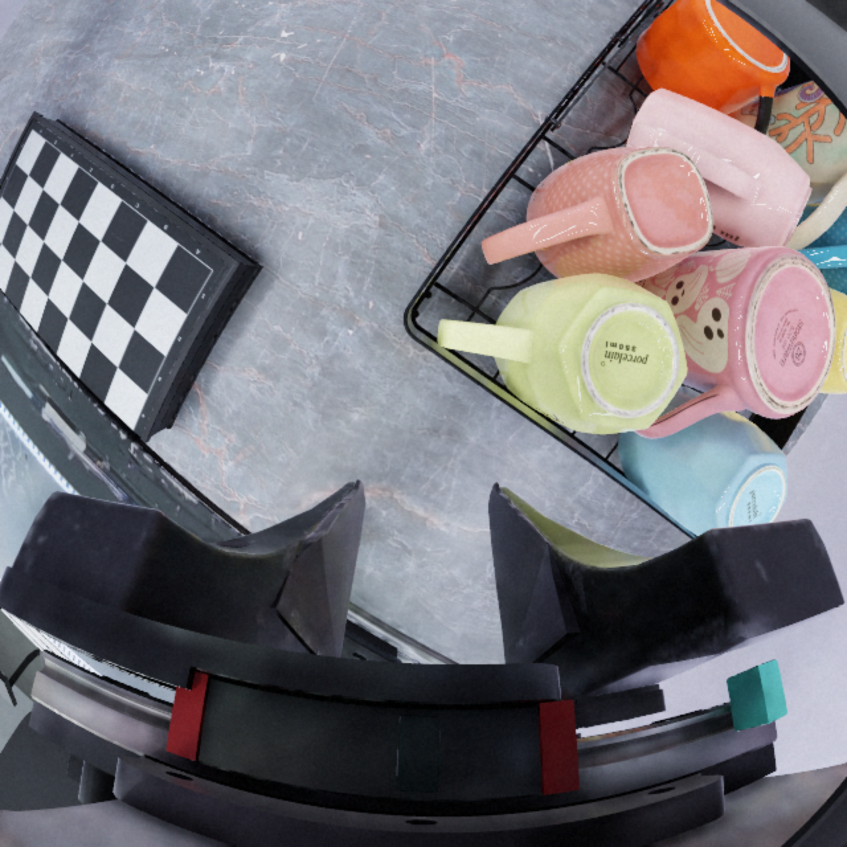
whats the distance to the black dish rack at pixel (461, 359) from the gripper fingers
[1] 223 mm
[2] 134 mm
2
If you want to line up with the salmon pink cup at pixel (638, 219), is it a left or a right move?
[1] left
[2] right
2
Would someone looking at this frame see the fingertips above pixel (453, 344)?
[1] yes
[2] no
2
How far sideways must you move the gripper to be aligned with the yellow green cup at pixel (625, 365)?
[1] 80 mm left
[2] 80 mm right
2
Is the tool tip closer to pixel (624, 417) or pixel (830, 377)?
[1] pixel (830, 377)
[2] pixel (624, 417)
2
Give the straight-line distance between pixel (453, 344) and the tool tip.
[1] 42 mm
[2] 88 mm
2
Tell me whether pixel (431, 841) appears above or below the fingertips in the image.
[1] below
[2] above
1
